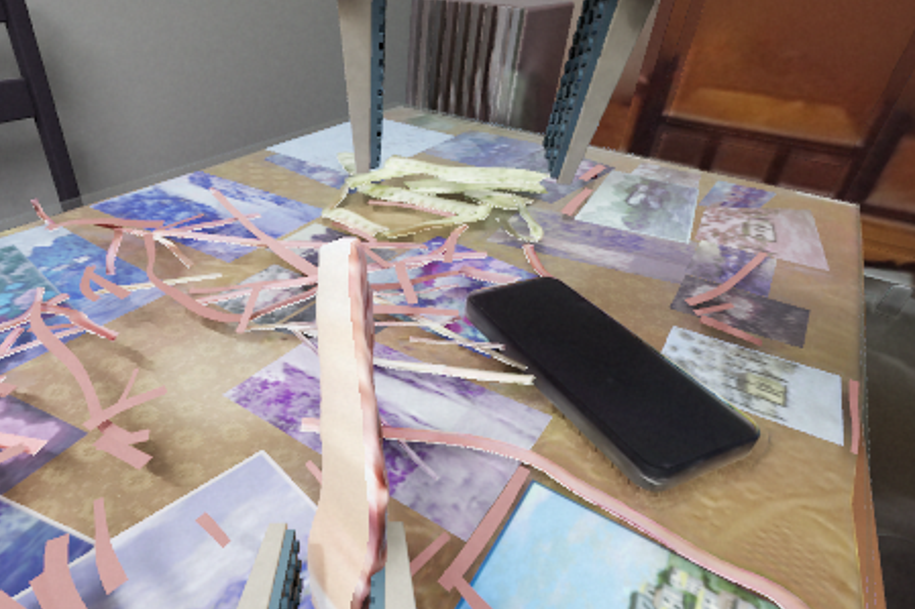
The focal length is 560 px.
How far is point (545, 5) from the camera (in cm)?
113.1
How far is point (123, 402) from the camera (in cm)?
26.8
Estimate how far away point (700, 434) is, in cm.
28.6
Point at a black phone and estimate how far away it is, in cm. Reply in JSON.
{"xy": [630, 422], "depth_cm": 29.1}
